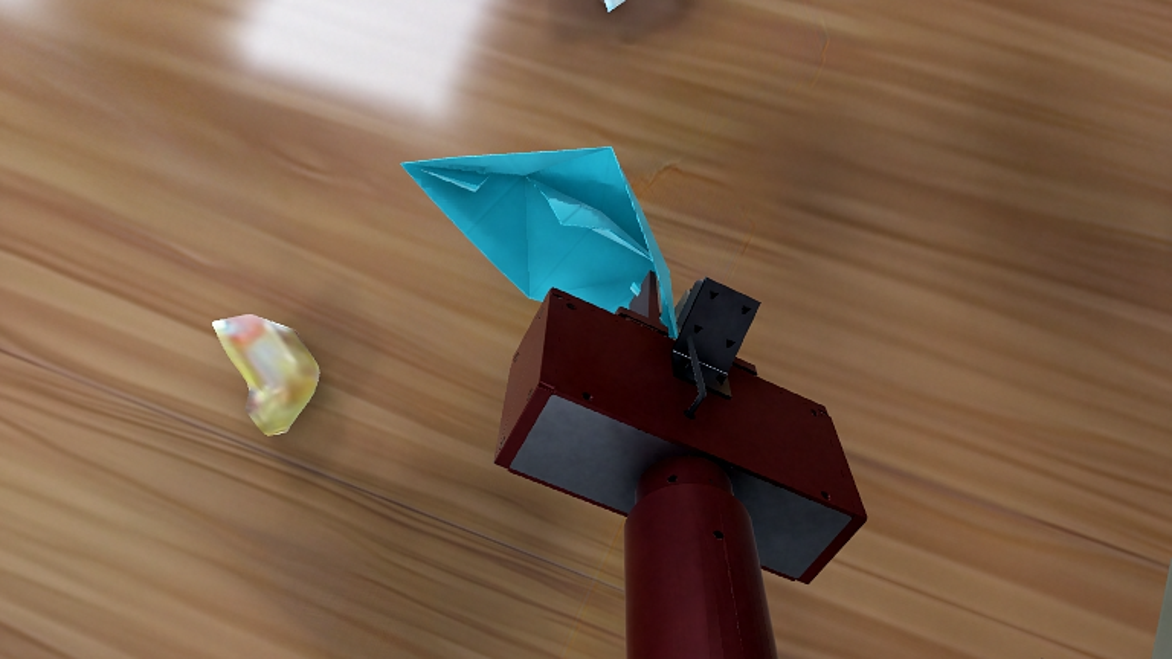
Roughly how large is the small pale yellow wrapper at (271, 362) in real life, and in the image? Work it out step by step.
True size ≈ 7.1 cm
Edge pixels: (254, 316), (293, 420)
Apparent size = √((293 - 254)² + (420 - 316)²) = 111 px
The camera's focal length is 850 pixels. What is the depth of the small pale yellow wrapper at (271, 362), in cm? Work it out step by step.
Distance = focal length · true size / apparent size = 850 · 7.1 / 111 = 54.4 cm
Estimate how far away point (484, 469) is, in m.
0.542
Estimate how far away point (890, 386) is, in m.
0.537
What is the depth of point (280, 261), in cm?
59.1
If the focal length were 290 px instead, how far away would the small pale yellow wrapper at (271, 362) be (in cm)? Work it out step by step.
Distance = focal length · true size / apparent size = 290 · 7.1 / 111 = 18.5 cm
